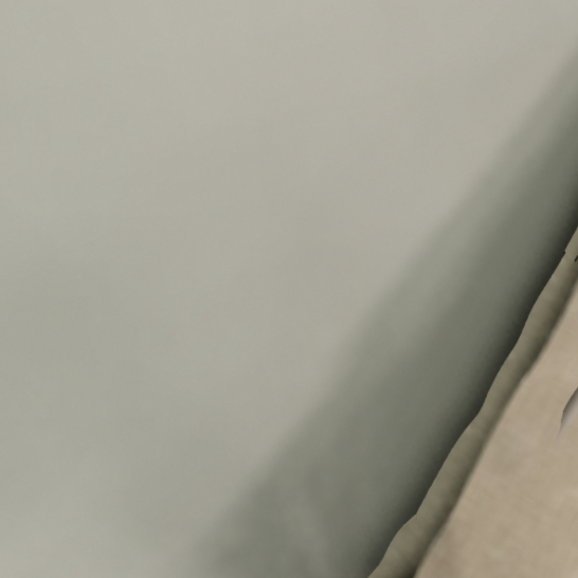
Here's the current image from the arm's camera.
Depth reading at the spot at pixel (224, 69), in inches?
5.9 in
What distance is the spot at pixel (23, 412) from the camera at, in inches?
6.5 in
Which of these two is further from the camera: the spot at pixel (505, 463), the spot at pixel (297, 52)?
the spot at pixel (297, 52)
From the camera, how far is the spot at pixel (567, 399), in inches?
4.8 in
The spot at pixel (52, 415): more than 12 in from the lens or not? Reply YES or NO.
NO
camera to the spot at pixel (201, 451) distance pls
I need it in inches.
6.3 in
The spot at pixel (201, 451) is how far from the spot at pixel (567, 399), in inches?
3.3 in
